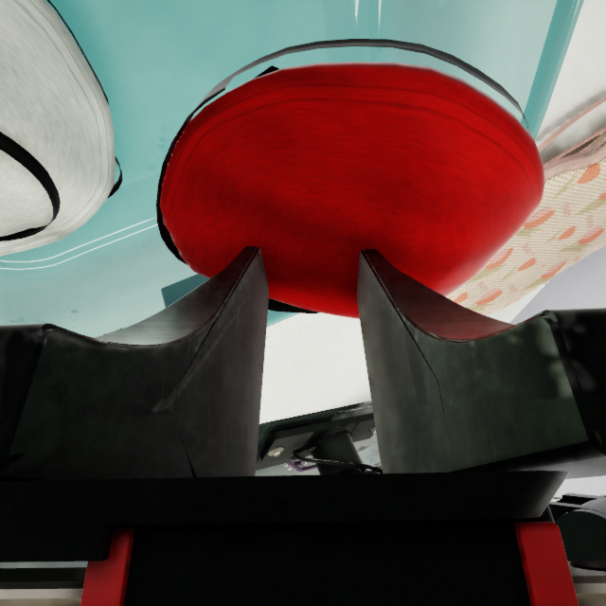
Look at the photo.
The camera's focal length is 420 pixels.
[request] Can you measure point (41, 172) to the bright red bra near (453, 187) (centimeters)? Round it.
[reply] 17 cm
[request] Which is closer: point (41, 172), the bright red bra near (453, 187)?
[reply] the bright red bra near (453, 187)
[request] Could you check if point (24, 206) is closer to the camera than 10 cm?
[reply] no
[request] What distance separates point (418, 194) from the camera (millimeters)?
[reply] 108 mm
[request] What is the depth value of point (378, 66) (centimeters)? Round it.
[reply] 9 cm
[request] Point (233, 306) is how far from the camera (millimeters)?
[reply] 94 mm
